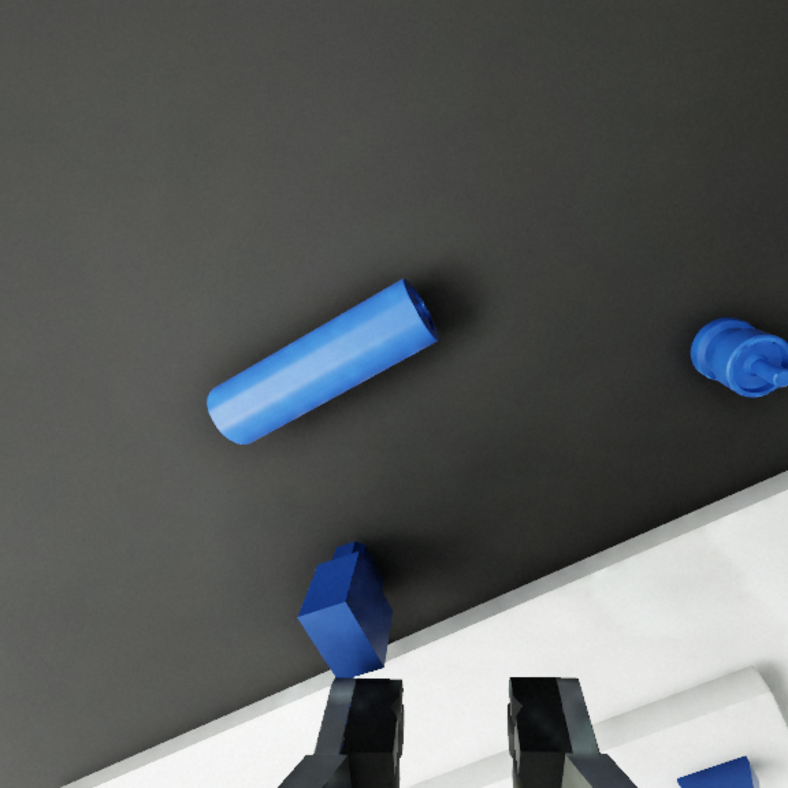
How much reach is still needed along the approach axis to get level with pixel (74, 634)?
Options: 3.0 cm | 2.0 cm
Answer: 3.0 cm
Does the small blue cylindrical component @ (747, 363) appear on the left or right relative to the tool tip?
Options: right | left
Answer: right
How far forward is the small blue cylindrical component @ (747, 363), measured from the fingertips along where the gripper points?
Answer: 1.5 cm
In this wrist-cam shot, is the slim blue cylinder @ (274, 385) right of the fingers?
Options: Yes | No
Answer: No
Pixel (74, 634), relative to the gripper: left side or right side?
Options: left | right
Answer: left
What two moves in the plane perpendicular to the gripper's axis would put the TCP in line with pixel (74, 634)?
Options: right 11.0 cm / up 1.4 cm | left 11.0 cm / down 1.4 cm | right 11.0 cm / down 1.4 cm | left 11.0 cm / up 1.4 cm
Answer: left 11.0 cm / down 1.4 cm
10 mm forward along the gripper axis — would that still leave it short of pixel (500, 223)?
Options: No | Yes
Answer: Yes
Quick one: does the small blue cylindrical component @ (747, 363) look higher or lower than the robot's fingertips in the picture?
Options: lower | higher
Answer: higher
